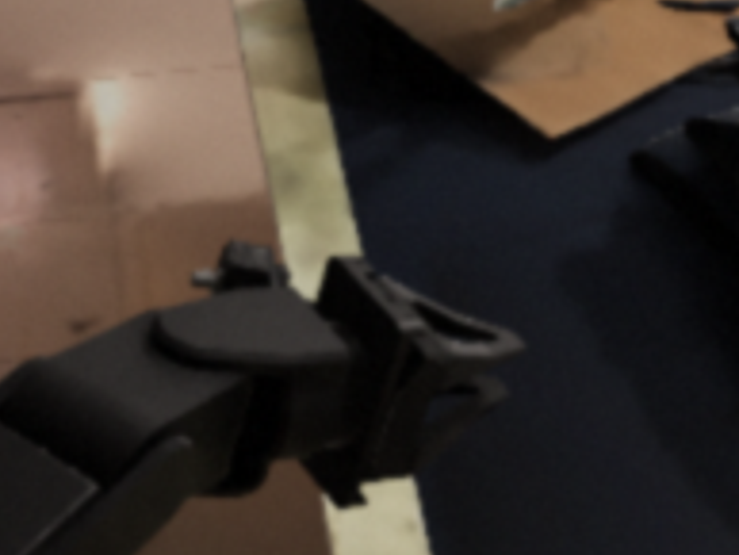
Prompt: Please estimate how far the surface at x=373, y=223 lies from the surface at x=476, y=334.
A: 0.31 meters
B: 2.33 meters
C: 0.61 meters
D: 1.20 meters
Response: A

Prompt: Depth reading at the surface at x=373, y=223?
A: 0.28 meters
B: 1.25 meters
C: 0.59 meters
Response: B

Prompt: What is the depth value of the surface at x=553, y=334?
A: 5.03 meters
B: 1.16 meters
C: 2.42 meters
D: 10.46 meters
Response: B

